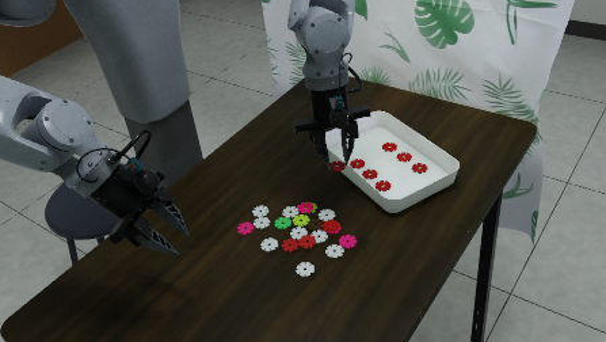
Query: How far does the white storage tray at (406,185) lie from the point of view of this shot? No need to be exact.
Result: About 46 inches.
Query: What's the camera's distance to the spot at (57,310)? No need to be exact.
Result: About 40 inches.
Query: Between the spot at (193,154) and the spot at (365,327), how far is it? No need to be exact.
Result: About 24 inches.
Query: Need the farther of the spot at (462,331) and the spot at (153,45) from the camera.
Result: The spot at (462,331).
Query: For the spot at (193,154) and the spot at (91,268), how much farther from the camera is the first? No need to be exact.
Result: About 10 inches.
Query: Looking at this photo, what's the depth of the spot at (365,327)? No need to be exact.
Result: About 37 inches.
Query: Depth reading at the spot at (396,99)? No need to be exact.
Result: About 56 inches.
